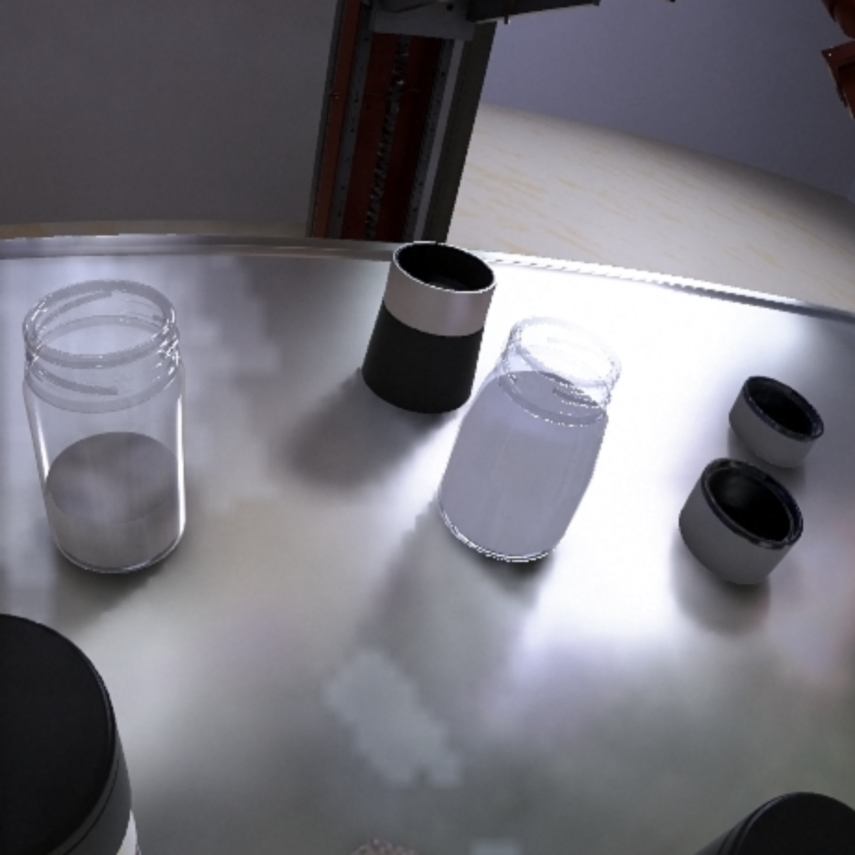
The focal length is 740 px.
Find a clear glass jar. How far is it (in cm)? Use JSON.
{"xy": [86, 381], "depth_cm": 19.1}
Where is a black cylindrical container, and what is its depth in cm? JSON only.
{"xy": [442, 310], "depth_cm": 30.0}
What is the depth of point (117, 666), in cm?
22.7
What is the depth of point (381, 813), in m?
0.20
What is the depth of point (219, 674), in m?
0.23
